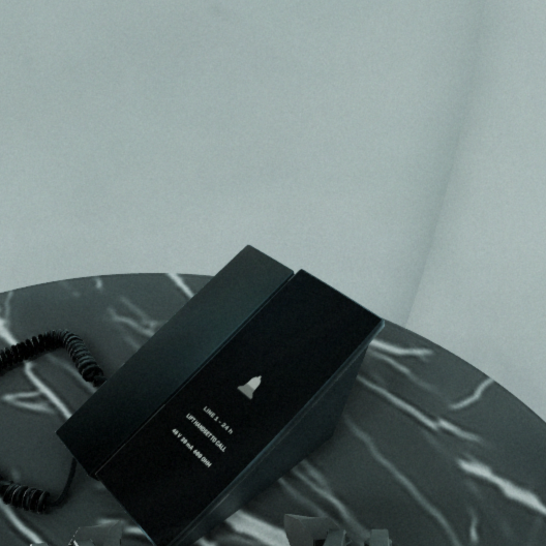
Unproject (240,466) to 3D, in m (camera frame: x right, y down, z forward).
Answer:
(-0.017, 0.108, 0.273)

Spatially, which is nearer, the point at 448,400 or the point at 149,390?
the point at 149,390

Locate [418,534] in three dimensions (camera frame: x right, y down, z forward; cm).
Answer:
(10.1, 16.5, 30.0)

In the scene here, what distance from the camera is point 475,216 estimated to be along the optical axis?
31.86 inches

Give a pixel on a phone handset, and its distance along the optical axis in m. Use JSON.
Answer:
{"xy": [140, 389], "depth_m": 0.316}

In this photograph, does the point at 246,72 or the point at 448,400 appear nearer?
the point at 448,400

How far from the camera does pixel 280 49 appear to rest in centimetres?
64.9

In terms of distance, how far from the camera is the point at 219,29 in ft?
1.99

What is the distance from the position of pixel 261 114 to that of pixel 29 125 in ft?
1.00

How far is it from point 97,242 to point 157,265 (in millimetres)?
101

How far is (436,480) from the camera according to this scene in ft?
1.11

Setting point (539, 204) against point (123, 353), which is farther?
point (539, 204)

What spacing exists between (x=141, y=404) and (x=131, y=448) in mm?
29

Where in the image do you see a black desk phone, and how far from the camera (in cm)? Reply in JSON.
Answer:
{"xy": [295, 395], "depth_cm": 29.5}

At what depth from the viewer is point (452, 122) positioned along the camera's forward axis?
80.1cm

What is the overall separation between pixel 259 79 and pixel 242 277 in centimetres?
40.5

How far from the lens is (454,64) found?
0.74 metres

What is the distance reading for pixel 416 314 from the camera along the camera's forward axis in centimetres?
100.3

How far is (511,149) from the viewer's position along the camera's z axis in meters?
0.71
